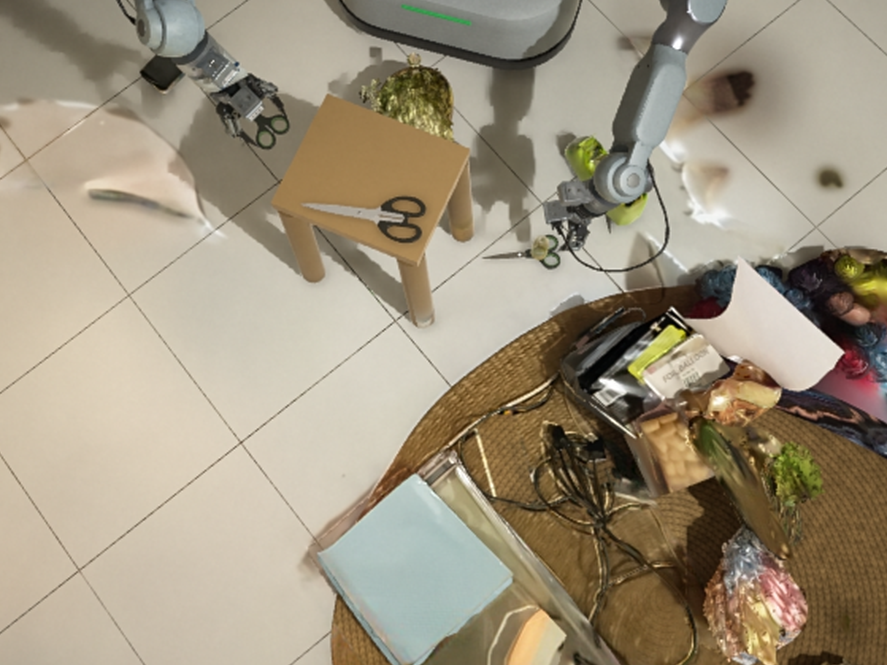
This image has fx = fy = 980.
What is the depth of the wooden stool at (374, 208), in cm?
183.1
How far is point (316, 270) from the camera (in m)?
2.15
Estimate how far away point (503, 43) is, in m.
2.19
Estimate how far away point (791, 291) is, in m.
2.04
